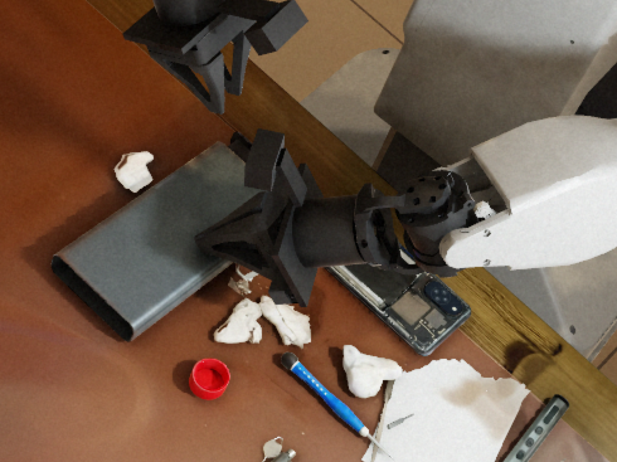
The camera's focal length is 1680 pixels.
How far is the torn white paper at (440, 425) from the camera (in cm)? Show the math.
Real span: about 10.3 cm
Edge pixels: (389, 400), (498, 453)
Apparent span = sqrt((498 - 389)^2 + (453 - 400)^2) = 121 px
Depth = focal length * real span / apparent span = 1680 * 10.3 / 121 = 143.0 cm
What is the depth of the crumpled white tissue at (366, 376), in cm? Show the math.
Real span: about 3.8 cm
Edge pixels: (359, 397), (374, 356)
Apparent span = sqrt((374 - 359)^2 + (397 - 356)^2) = 44 px
Depth = focal length * real span / apparent span = 1680 * 3.8 / 44 = 145.1 cm
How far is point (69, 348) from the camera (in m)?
1.36
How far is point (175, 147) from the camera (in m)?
1.53
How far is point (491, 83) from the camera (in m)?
1.64
